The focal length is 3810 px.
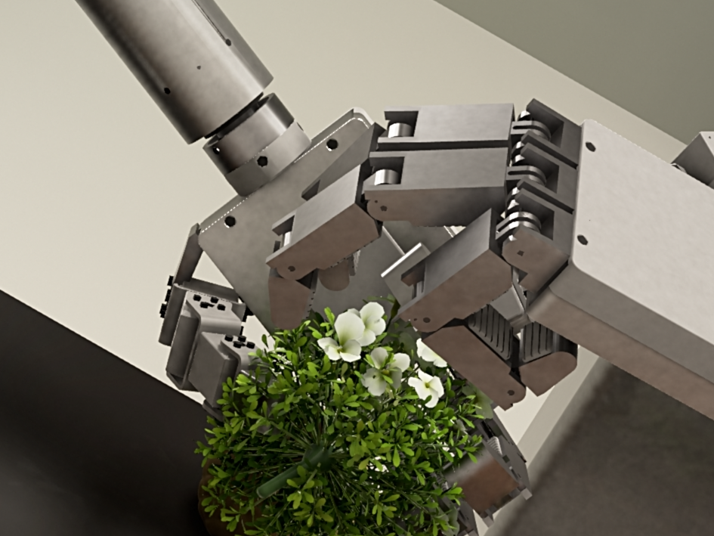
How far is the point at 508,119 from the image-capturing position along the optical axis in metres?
1.56

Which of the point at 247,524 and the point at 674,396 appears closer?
the point at 674,396

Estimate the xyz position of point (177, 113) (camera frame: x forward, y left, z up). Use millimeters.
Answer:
(1734, 82, 70)

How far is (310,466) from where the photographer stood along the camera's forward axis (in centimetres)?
165.7

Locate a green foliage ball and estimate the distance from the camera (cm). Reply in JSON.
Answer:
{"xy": [320, 515], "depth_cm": 164.8}

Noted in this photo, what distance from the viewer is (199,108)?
5.668 feet

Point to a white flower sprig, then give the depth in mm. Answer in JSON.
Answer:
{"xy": [364, 329], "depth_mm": 1667}

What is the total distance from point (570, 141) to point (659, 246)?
5.7cm

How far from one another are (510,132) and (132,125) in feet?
6.94

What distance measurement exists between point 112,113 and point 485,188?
2145mm

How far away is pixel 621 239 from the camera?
1.53m

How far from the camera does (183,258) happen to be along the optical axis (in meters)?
1.77

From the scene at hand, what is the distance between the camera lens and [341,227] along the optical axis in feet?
5.08

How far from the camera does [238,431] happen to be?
1.68 m

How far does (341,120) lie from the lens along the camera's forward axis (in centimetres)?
175.5

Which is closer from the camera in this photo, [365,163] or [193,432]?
[365,163]

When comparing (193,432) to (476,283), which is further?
(193,432)

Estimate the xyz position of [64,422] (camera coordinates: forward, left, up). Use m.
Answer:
(1.856, 0.143, -0.076)

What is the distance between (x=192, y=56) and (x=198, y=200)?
1877 millimetres
